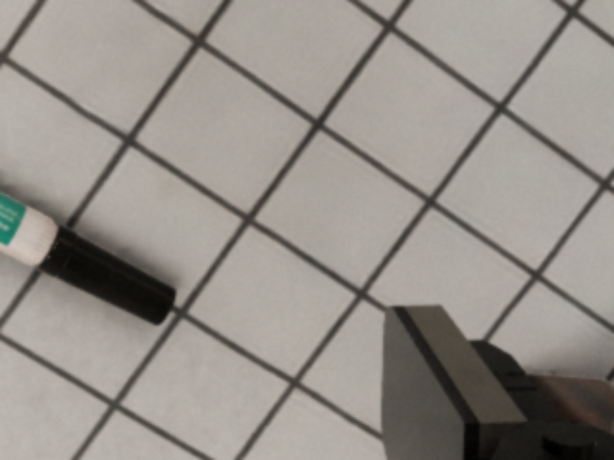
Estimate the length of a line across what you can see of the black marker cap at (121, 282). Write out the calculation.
Actual size ≈ 4.3 cm
Edges: (52, 248), (170, 307)
Size in the image = sqrt((170 - 52)^2 + (307 - 248)^2) = 132 px
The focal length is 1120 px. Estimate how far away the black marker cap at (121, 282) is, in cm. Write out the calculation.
Distance = focal length * actual size / size in the image = 1120 * 4.3 / 132 = 36.5 cm
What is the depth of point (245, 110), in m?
0.36
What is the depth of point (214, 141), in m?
0.36
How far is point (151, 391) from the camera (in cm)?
37.6
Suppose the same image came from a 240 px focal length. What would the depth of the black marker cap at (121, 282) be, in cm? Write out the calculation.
Distance = focal length * actual size / size in the image = 240 * 4.3 / 132 = 7.8 cm
